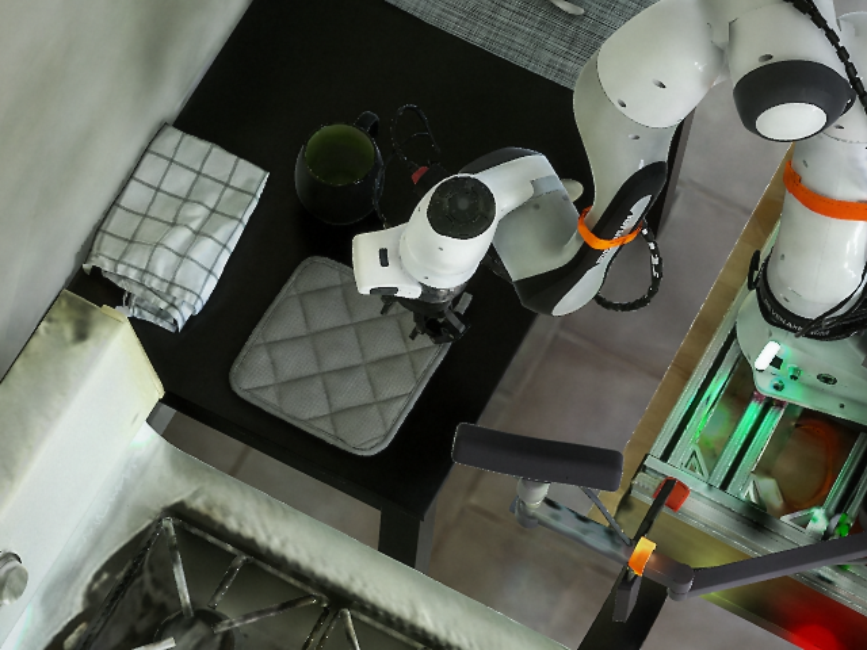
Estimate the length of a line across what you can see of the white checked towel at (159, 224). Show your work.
Actual span ≈ 15.2 cm
Edge pixels: (113, 201), (227, 258)
Apparent span = √((227 - 113)² + (258 - 201)²) = 127 px
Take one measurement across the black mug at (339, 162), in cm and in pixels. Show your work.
Actual span ≈ 12.1 cm
Edge pixels: (339, 121), (339, 224)
Apparent span = 224 - 121 = 103 px
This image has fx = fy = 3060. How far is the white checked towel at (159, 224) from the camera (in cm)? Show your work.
Distance = focal length × actual span / apparent span = 3060 × 15.2 / 127 = 366.2 cm
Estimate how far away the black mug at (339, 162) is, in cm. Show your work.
Distance = focal length × actual span / apparent span = 3060 × 12.1 / 103 = 359.5 cm
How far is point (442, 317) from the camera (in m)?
3.377
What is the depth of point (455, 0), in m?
3.792
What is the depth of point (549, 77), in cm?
375.1
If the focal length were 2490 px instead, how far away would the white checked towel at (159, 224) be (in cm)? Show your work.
Distance = focal length × actual span / apparent span = 2490 × 15.2 / 127 = 298.0 cm
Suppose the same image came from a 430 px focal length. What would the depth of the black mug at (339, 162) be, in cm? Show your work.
Distance = focal length × actual span / apparent span = 430 × 12.1 / 103 = 50.5 cm
